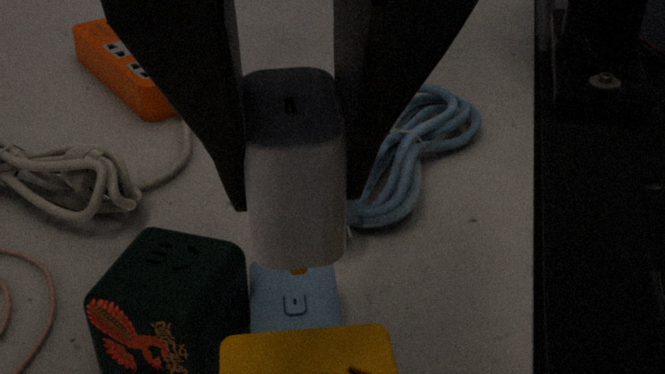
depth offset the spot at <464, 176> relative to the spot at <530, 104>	-9 cm
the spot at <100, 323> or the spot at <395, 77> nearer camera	The spot at <395, 77>
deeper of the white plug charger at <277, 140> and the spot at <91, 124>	The spot at <91, 124>
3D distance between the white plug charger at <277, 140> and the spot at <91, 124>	42 cm
